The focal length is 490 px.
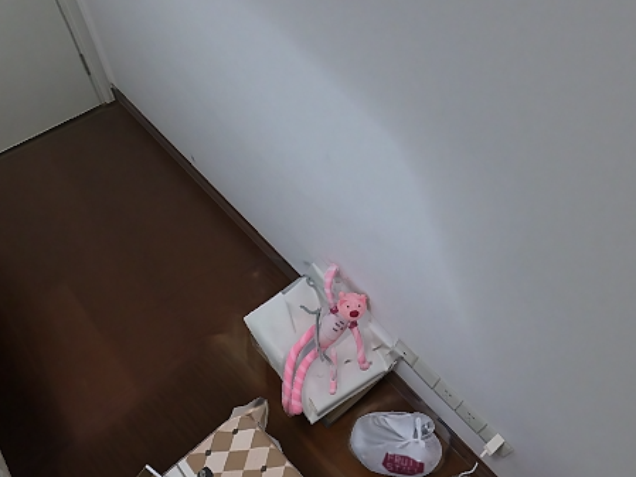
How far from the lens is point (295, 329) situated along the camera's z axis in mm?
1681

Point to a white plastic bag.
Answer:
(412, 443)

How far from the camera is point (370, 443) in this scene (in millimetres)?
1509

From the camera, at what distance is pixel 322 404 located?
153.5cm

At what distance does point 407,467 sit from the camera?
57.72 inches

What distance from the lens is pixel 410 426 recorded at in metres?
1.502

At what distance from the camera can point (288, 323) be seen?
66.55 inches

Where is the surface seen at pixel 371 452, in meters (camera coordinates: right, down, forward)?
(0.170, 0.675, 1.503)

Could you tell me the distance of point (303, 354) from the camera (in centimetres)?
163.2

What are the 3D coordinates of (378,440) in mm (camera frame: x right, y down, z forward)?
(191, 636, 1499)

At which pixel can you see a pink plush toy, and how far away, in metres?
(346, 305), 1.518 metres

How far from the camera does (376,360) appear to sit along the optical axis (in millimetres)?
1626
